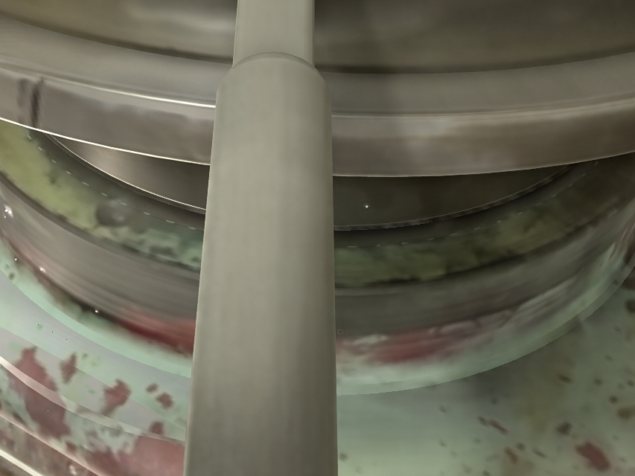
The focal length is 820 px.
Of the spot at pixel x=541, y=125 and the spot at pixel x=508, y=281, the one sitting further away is the spot at pixel x=508, y=281.
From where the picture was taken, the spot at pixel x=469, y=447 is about 30 cm away.
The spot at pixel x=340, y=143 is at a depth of 18 cm.
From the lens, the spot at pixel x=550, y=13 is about 18 cm away.
